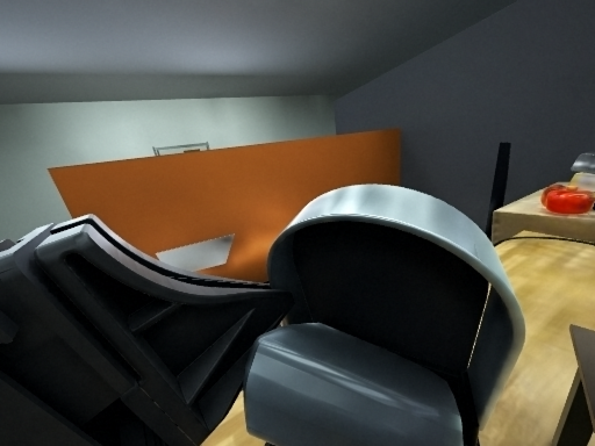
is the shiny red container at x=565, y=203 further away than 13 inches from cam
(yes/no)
yes
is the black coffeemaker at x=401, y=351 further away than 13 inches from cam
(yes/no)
no
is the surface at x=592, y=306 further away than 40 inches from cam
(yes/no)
no
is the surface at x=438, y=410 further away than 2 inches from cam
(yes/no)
yes
